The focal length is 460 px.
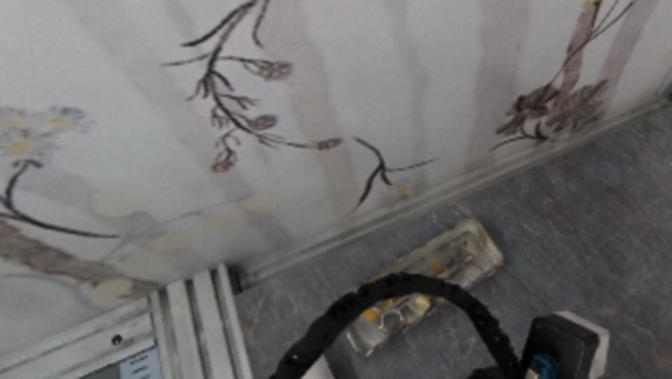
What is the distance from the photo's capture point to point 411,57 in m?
0.407

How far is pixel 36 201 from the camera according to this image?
0.431 m

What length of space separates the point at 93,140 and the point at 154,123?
4.1 centimetres

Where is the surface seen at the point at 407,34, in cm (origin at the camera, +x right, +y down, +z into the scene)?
(6.5, -13.5, 37.9)

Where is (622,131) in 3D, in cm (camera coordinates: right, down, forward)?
(43.5, -8.7, 60.6)

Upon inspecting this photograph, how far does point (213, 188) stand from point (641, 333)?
511 millimetres

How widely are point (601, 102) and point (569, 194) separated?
0.161m

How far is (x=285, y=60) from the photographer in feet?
1.207

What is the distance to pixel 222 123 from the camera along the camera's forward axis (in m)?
0.413

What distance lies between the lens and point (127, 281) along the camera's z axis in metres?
0.598

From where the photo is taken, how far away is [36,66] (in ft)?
1.047

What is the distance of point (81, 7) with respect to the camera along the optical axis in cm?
29.1

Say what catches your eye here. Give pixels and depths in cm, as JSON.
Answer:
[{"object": "grey tray", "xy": [464, 243], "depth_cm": 58.7}]

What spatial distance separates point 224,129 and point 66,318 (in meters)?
0.341

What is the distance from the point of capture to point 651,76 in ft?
1.941
